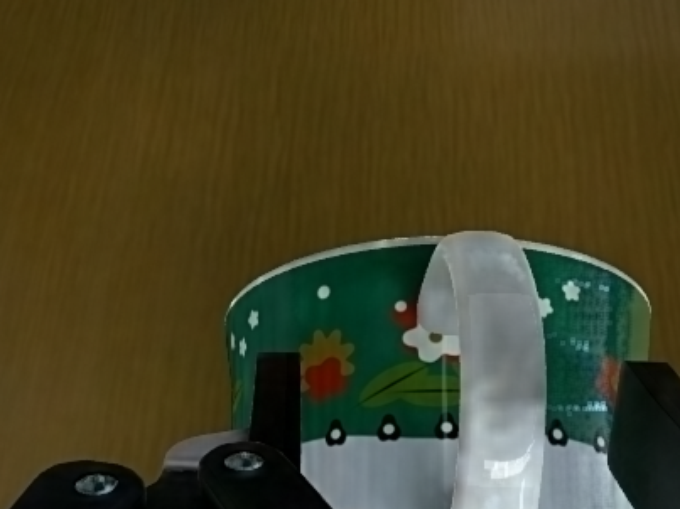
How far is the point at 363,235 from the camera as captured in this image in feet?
1.183

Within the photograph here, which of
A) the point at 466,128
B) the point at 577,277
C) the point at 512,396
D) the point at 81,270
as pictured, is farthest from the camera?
the point at 466,128

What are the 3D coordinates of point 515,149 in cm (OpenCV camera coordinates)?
(7.0, -4.2, 38.5)

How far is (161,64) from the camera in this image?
403mm

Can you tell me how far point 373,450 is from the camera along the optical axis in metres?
0.201

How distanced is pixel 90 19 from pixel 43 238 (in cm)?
11.4

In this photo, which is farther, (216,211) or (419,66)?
(419,66)

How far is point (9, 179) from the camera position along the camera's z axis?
0.369 m

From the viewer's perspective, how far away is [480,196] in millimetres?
372

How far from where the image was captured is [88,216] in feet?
1.183

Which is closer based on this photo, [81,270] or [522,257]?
[522,257]

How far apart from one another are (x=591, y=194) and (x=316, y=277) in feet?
0.608

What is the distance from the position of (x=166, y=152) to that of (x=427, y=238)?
0.618 feet

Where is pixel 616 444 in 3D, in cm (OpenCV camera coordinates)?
(4.9, 3.4, 16.7)

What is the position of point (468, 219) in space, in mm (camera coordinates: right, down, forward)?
(49, -13, 366)

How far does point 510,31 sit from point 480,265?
0.264 metres

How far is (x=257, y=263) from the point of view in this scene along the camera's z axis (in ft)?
1.155

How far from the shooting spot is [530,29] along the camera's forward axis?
16.55 inches

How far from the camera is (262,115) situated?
390mm

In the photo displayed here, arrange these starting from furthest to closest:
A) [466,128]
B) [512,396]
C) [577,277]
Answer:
1. [466,128]
2. [577,277]
3. [512,396]

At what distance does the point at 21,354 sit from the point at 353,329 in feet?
0.537

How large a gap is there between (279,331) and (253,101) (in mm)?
186

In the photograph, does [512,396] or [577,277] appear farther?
[577,277]
